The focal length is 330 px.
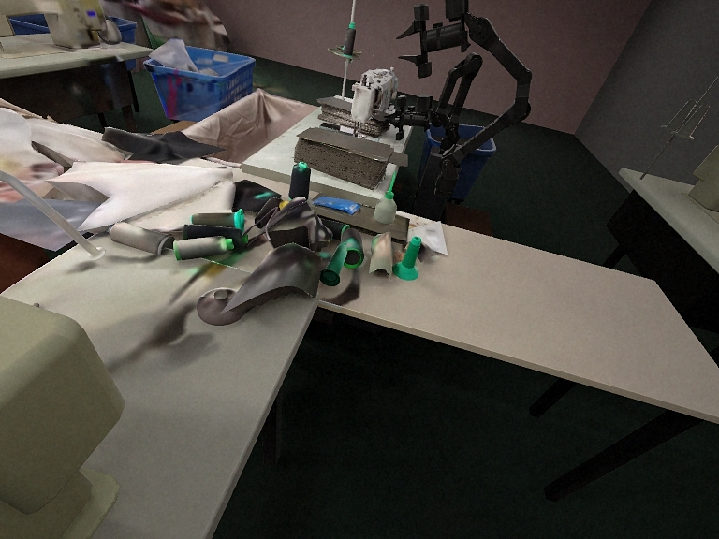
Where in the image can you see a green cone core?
[412, 251]

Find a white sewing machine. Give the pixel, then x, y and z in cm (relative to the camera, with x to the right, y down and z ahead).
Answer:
(383, 83), at (11.0, -85.7, 152.2)

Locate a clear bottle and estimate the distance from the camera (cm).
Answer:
(389, 210), 99.4 cm

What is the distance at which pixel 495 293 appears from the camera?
906 mm

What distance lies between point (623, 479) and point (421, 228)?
1.29 meters

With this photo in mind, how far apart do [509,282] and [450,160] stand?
0.47 m

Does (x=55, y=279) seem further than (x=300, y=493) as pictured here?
No

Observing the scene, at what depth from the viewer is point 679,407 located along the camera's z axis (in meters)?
0.72

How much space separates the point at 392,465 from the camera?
119.3 cm

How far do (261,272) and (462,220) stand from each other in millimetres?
1358

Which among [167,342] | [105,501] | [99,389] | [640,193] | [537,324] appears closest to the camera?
[99,389]

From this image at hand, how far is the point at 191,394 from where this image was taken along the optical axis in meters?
0.53

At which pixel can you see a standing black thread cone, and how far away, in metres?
[304, 172], 1.013 metres

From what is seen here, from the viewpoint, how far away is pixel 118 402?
38.8 cm

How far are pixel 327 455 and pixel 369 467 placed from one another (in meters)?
0.16

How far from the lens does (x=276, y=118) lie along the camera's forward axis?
2.04 meters

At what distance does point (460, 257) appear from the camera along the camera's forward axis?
100.7 centimetres

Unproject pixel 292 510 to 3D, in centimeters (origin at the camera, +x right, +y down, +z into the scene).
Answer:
(-21.1, 76.2, 104.3)

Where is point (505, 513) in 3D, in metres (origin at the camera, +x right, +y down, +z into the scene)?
(0.503, 0.842, 1.140)

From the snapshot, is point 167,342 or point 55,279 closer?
point 167,342

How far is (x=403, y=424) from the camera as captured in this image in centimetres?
131.5
